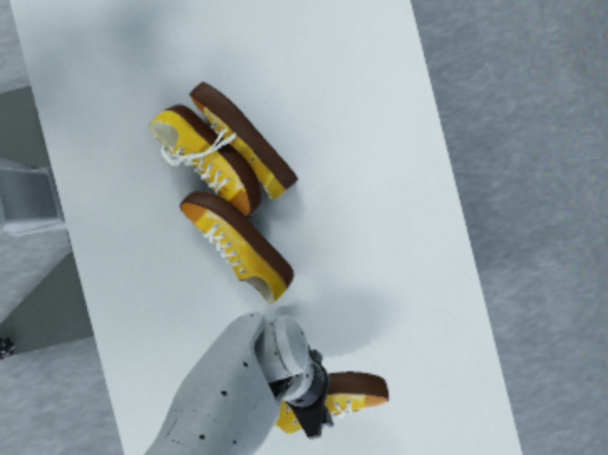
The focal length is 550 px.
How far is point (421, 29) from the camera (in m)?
1.769
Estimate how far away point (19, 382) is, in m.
1.702
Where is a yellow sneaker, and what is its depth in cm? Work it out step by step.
Pixel: (223, 221)
Edges: (190, 192), (282, 292)
Apparent span = √((282 − 190)² + (292 − 192)²) = 136 px
Actual span ≈ 23.0 cm
Distance from the camera = focal length × actual span / apparent span = 550 × 23.0 / 136 = 93.0 cm
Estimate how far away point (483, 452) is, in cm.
100.5
